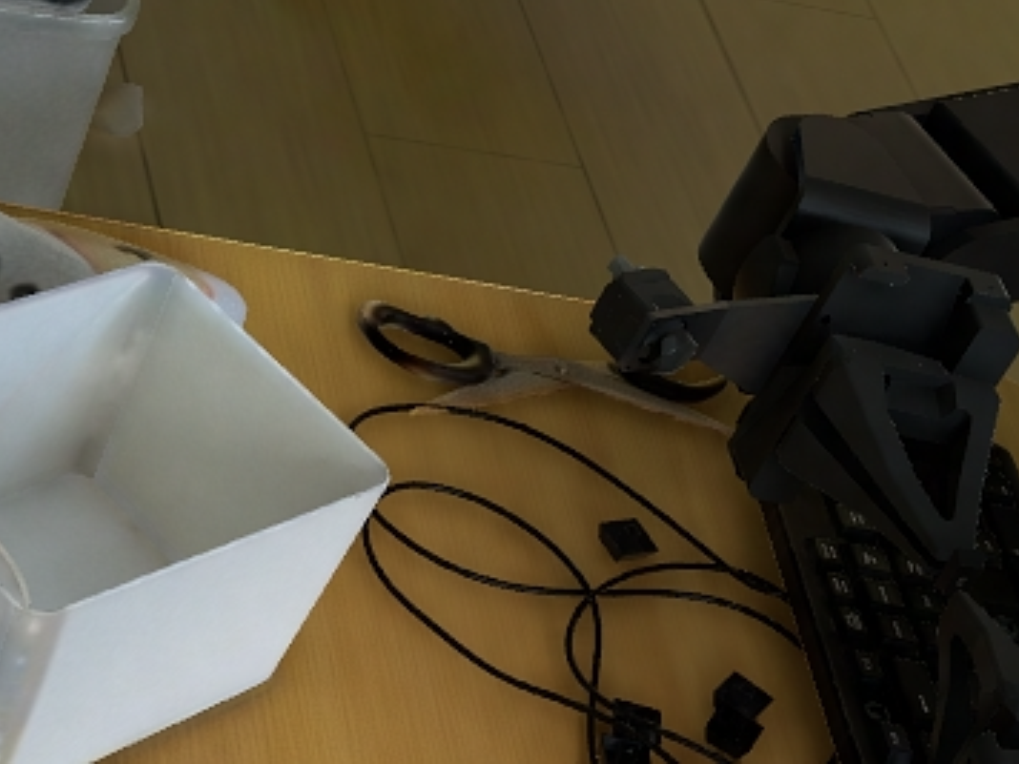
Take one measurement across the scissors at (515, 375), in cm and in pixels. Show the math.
Physical span ~ 14.3 cm
Edges: (372, 345), (712, 418)
Span in pixels = sqrt((712 - 372)**2 + (418 - 345)**2) = 348 px
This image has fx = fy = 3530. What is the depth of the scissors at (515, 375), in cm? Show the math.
Distance = focal length * physical span / span in pixels = 3530 * 14.3 / 348 = 145.1 cm
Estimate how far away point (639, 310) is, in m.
1.195
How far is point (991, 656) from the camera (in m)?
1.098
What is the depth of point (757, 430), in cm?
124.4
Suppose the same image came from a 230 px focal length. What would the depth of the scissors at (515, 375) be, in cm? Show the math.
Distance = focal length * physical span / span in pixels = 230 * 14.3 / 348 = 9.5 cm
